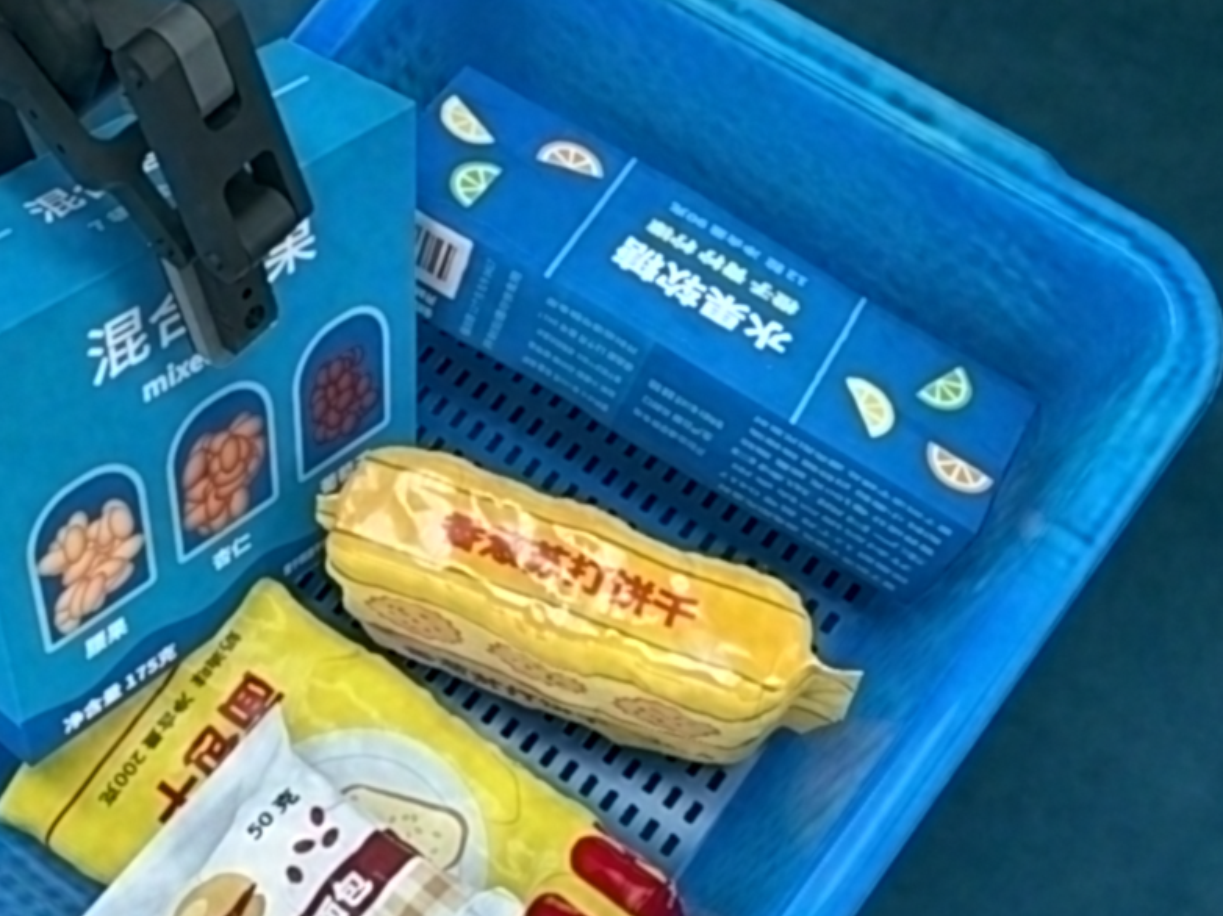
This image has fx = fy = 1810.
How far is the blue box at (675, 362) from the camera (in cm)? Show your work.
Physical size ≈ 7.3 cm
Edges: (629, 440), (755, 230)
Apparent size = √((755 - 629)² + (440 - 230)²) = 245 px
Distance = focal length × physical size / apparent size = 1810 × 7.3 / 245 = 53.9 cm
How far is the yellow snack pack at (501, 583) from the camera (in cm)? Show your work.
Physical size ≈ 15.9 cm
Edges: (317, 512), (842, 717)
Apparent size = √((842 - 317)² + (717 - 512)²) = 564 px
Distance = focal length × physical size / apparent size = 1810 × 15.9 / 564 = 51.0 cm
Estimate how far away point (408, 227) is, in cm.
50.5
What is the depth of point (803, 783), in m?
0.498
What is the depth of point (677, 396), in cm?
51.9
